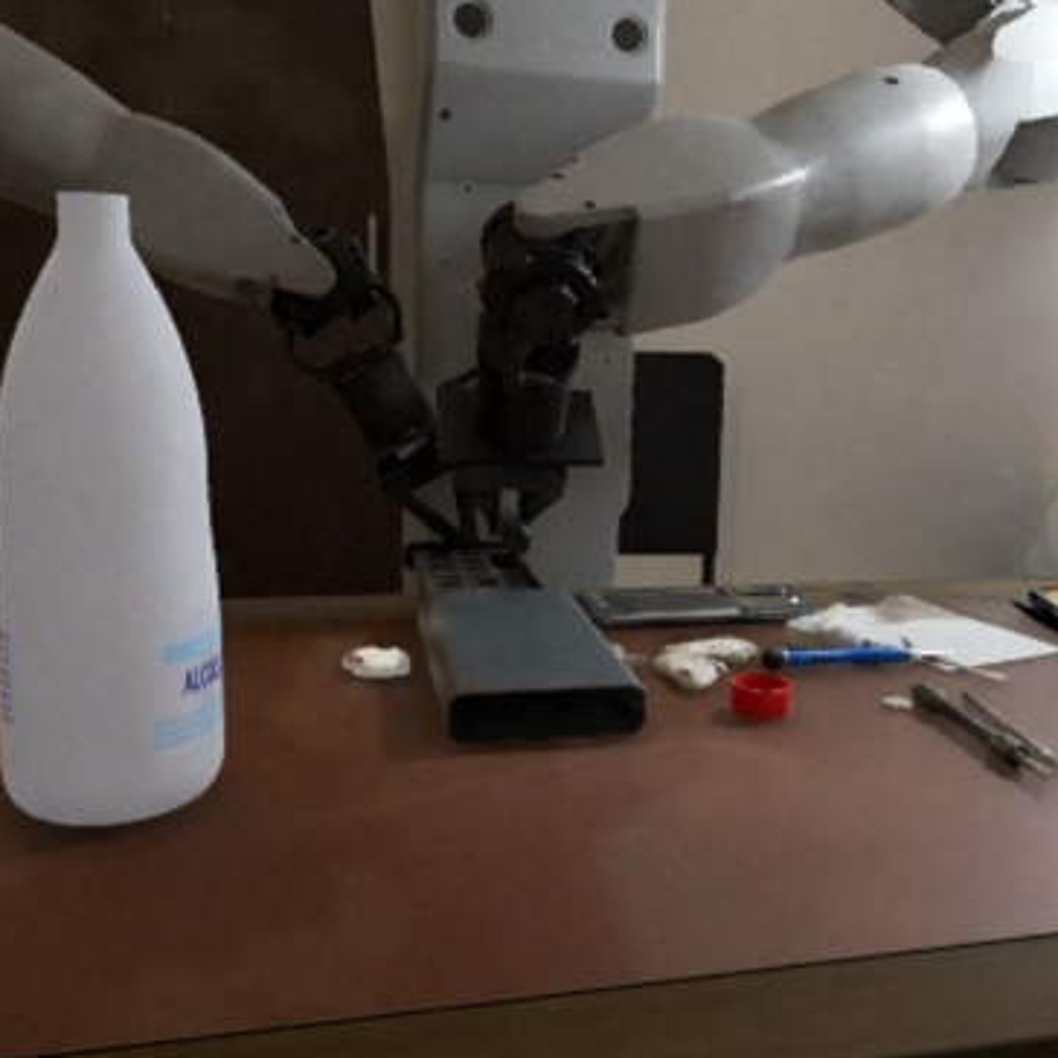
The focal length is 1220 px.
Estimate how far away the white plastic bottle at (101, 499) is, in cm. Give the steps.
True span ≈ 23.9 cm
Edge pixels: (91, 192), (113, 822)
Span in the image = √((113 - 91)² + (822 - 192)²) = 630 px
Distance = focal length · true span / span in the image = 1220 · 23.9 / 630 = 46.3 cm
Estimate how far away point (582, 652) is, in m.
0.64
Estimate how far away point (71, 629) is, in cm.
45.5
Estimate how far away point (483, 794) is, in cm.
52.2
